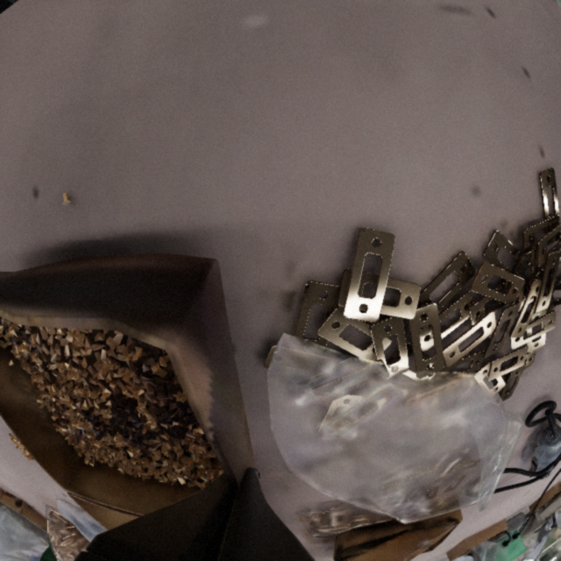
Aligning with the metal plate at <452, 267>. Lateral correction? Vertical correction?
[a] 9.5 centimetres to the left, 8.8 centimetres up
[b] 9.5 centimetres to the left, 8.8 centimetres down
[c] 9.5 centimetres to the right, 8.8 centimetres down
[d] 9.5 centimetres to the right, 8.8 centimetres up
[d]
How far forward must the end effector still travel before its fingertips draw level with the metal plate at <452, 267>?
1.6 centimetres
